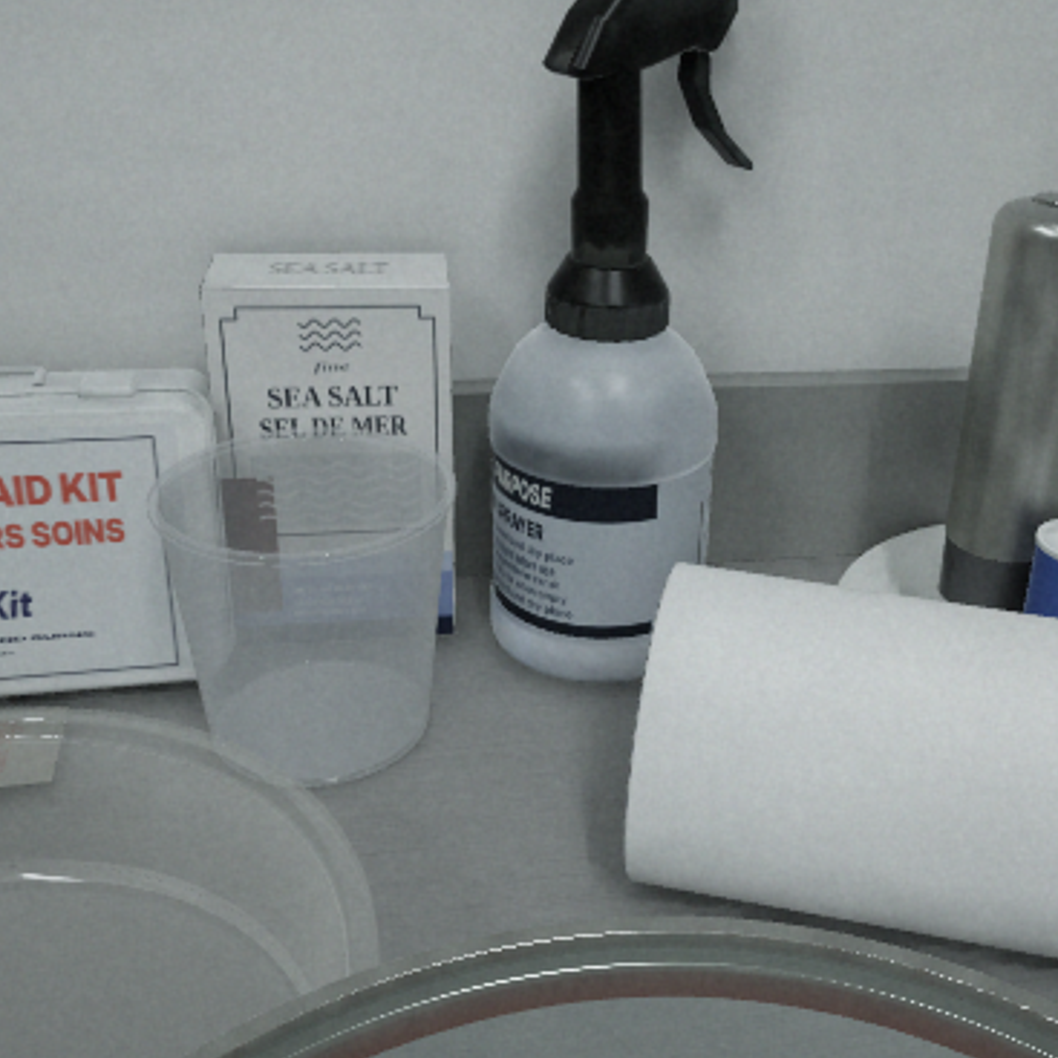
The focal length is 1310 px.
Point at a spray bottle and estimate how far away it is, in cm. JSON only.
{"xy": [601, 459], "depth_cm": 53.5}
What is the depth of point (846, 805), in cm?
42.0
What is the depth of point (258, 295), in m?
0.528
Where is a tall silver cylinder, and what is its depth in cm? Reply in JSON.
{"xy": [1016, 410], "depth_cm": 54.7}
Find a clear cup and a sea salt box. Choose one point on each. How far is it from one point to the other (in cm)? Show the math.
Clear cup: pixel (243, 520), depth ≈ 54.7 cm
Sea salt box: pixel (399, 358), depth ≈ 55.1 cm
Gap across the image ≈ 9.4 cm
Depth gap = 55.1 − 54.7 = 0.4 cm
Straight-line distance = √(gap across the image² + depth gap²) = √(9.4² + 0.4²) = 9.4 cm
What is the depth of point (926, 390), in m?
0.675
